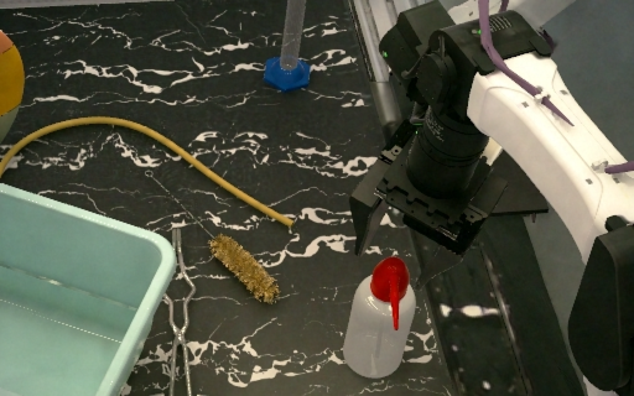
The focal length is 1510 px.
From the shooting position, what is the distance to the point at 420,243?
159.0cm

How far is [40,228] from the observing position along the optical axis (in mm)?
1400

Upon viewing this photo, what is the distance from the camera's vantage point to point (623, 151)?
1706 mm

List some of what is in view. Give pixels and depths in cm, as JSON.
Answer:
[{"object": "tan tube", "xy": [108, 120], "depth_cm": 164.1}, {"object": "clear graduated cylinder", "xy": [296, 74], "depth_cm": 170.8}, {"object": "brown test tube brush", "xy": [247, 270], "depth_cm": 151.6}]

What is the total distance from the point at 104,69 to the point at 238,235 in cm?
27.6

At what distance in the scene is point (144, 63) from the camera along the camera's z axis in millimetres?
1712

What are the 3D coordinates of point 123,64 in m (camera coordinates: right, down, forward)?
(-0.219, -0.151, 1.707)

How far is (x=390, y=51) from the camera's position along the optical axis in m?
1.262

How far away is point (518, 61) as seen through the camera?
114.1cm

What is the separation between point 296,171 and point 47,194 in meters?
0.267

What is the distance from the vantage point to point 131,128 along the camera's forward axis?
1.642 meters

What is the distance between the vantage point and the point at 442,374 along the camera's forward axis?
1.483 metres

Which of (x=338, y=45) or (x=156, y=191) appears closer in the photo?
(x=156, y=191)

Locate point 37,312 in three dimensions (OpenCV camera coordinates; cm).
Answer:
(-27.2, 11.2, 147.1)

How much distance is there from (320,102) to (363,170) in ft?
0.356

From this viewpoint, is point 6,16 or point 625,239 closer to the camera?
point 625,239

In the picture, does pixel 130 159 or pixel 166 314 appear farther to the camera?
pixel 130 159

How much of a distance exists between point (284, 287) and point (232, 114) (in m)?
0.243
